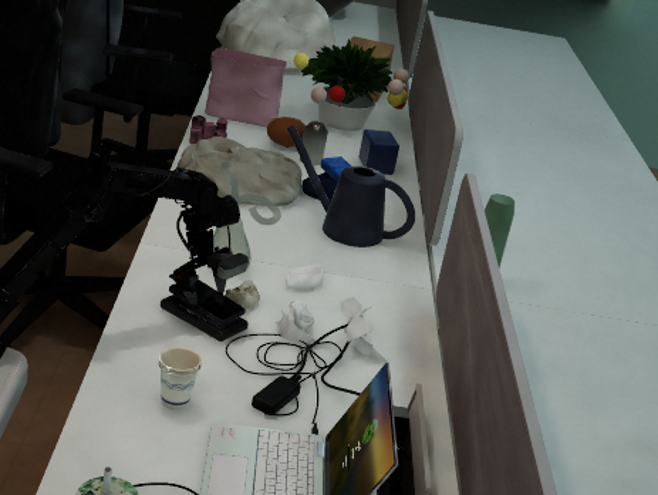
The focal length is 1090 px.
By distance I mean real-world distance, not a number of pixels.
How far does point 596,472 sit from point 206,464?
0.751 meters

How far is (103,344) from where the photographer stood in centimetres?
219.7

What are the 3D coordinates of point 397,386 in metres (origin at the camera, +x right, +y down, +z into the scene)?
(0.141, 0.286, 2.243)

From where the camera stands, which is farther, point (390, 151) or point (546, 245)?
point (390, 151)

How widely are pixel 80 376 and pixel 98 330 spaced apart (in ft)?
0.912

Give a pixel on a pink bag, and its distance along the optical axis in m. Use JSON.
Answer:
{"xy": [252, 94], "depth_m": 3.427}

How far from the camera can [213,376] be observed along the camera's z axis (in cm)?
216.3

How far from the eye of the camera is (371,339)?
239.6 centimetres

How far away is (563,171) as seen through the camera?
11.709 feet

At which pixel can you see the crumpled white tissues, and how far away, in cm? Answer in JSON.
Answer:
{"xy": [351, 307], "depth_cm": 248.1}

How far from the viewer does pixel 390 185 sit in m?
2.775

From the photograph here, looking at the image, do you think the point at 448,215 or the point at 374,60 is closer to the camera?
the point at 448,215

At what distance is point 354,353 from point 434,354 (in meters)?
0.182

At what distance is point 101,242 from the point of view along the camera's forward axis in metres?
3.181

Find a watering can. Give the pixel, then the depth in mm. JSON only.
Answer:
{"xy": [354, 185], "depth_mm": 2749}

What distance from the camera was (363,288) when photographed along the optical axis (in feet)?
8.545

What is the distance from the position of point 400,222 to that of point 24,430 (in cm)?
121.6

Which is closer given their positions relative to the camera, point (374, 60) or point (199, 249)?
point (199, 249)

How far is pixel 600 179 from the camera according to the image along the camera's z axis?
139.95 inches

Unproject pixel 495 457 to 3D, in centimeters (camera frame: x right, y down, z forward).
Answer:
(26.1, 32.9, 170.9)
